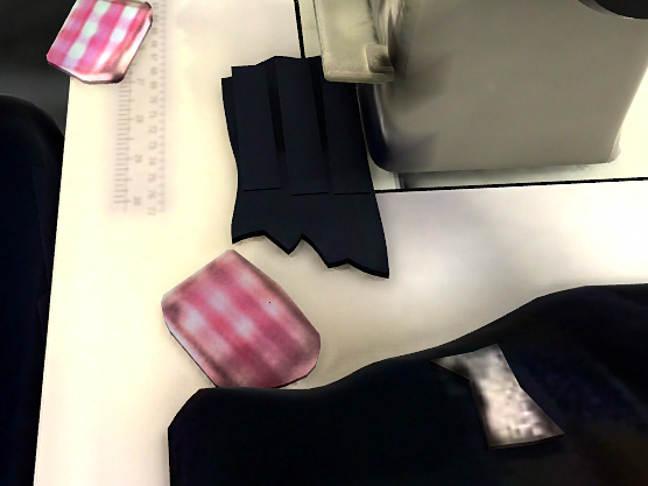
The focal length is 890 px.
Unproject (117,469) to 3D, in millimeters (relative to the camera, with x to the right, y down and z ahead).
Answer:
(-78, 85, 334)

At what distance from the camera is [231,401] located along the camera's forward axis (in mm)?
332

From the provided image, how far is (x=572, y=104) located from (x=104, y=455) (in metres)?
0.246

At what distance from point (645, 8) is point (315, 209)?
0.576 ft

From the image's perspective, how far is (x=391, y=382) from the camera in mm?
336

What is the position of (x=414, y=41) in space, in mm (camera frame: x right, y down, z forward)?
(36, -79, 350)

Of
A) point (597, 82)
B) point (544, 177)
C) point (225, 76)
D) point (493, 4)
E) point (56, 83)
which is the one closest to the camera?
point (493, 4)

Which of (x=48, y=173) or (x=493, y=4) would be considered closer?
(x=493, y=4)

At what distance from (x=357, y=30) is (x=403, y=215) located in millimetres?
85

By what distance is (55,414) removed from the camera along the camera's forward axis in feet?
1.135

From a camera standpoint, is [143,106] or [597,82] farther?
[143,106]

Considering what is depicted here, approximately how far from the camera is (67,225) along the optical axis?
1.304 ft

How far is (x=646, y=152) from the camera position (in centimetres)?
43.7

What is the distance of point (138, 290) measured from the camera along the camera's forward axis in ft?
1.246

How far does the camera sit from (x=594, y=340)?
13.61 inches

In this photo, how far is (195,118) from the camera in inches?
17.24

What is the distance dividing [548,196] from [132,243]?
194mm
